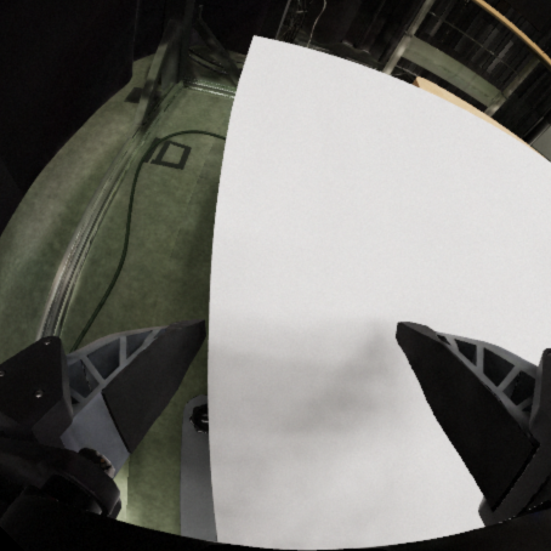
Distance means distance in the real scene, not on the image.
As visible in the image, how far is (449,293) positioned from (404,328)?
0.058 m

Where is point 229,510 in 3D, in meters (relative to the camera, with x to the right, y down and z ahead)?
(-0.020, 0.088, 0.085)

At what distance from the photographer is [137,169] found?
0.786m

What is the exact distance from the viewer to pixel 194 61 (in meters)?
1.049

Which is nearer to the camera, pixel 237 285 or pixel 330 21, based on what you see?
pixel 237 285

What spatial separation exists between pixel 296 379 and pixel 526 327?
169 mm

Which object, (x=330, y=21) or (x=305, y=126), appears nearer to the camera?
(x=305, y=126)

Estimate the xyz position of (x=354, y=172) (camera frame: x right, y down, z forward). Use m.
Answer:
(0.046, -0.060, 0.160)

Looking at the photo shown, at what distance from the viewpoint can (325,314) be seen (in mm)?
123

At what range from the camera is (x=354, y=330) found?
124 mm

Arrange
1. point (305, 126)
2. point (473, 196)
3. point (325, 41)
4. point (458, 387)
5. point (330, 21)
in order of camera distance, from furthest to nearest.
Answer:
point (325, 41) → point (330, 21) → point (473, 196) → point (305, 126) → point (458, 387)

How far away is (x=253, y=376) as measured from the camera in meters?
0.107

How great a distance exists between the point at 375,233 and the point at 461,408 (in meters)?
0.102

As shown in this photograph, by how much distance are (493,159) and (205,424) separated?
2.009ft

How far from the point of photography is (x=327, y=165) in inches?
6.18

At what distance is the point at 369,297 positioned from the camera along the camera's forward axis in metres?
0.131

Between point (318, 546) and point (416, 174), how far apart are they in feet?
0.719

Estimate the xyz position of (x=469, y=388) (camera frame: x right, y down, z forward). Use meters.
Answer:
(0.050, 0.032, 0.063)

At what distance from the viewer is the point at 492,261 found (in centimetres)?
16.4

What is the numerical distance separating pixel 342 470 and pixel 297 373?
4.6 cm

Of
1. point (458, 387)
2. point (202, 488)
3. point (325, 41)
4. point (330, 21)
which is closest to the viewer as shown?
point (458, 387)

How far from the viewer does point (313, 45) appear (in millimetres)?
1383

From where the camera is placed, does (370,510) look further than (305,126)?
No
